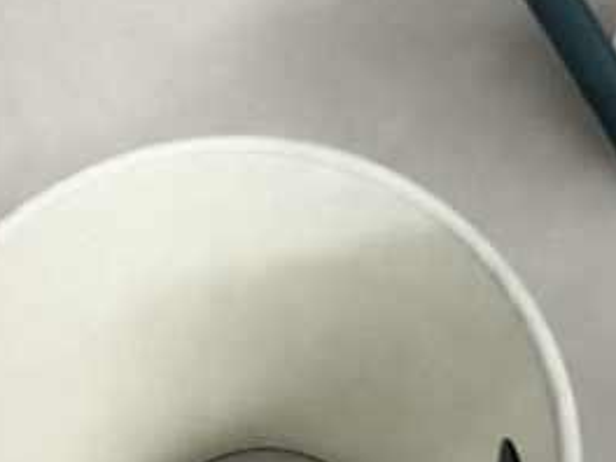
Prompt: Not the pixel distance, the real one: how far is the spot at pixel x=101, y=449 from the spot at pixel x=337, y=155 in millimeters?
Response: About 84 millimetres

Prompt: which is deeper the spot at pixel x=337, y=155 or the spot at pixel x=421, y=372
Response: The spot at pixel x=421, y=372

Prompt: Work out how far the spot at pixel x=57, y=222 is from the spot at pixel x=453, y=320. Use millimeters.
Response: About 60 millimetres

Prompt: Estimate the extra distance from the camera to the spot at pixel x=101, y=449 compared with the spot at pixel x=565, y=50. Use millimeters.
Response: About 34 millimetres

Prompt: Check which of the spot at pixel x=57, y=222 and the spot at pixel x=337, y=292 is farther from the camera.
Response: The spot at pixel x=337, y=292

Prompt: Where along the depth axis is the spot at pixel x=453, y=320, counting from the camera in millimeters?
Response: About 149 millimetres

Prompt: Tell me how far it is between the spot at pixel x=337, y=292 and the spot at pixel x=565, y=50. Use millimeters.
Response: About 54 millimetres

